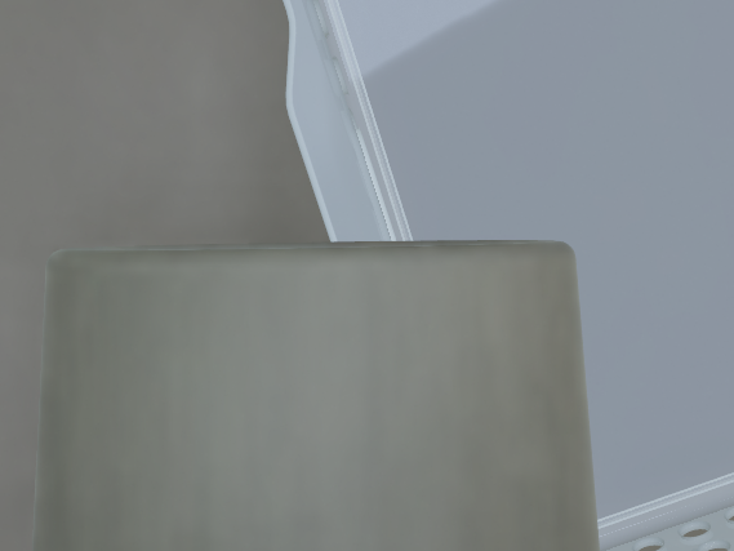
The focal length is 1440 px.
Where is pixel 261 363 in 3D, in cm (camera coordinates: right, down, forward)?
(-1.1, 0.9, 14.7)

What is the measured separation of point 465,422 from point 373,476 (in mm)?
12

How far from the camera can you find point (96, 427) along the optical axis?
0.509ft

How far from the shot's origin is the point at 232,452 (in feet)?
0.48

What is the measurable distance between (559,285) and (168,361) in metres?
0.04

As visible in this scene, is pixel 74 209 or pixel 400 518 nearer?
pixel 400 518

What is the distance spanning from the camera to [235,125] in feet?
1.11

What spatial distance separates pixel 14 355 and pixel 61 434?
0.18m

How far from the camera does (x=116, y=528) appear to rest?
0.15 meters

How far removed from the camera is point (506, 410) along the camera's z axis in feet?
0.51

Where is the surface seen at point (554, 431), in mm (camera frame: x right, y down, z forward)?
(21, 17, 160)

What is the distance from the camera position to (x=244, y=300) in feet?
0.48

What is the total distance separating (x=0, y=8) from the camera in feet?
1.08

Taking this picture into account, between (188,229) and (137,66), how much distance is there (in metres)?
0.04

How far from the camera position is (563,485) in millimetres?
161

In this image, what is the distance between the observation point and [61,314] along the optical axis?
16.2cm

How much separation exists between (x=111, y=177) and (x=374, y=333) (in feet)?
0.66

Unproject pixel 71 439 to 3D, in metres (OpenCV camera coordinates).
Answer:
(-0.033, 0.018, 0.159)

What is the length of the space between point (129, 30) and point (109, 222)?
0.04 meters
